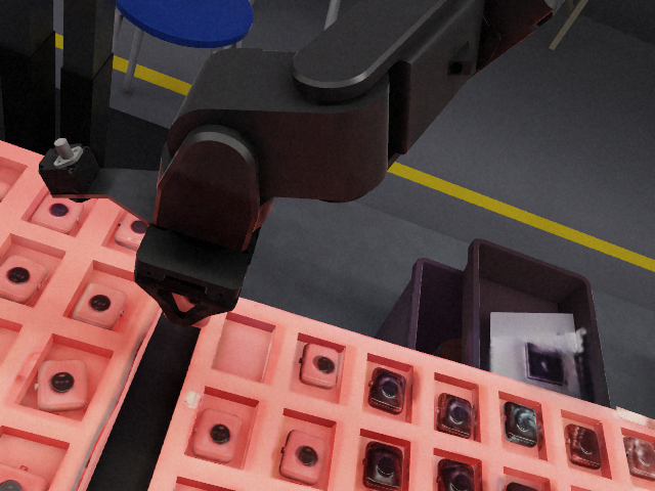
point (145, 240) distance to camera:
380 mm
point (89, 21)-point (236, 40) closer to camera:
Point (89, 21)
lens-to-point (393, 315) distance:
1428 mm
point (22, 387) z distance from camera:
455 mm
spatial distance point (51, 439) to point (89, 21):
648 mm
camera-to-point (51, 439) distance:
441 mm
camera depth of point (17, 330):
490 mm
Euclidean distance point (145, 240) to point (236, 40):
1142 mm
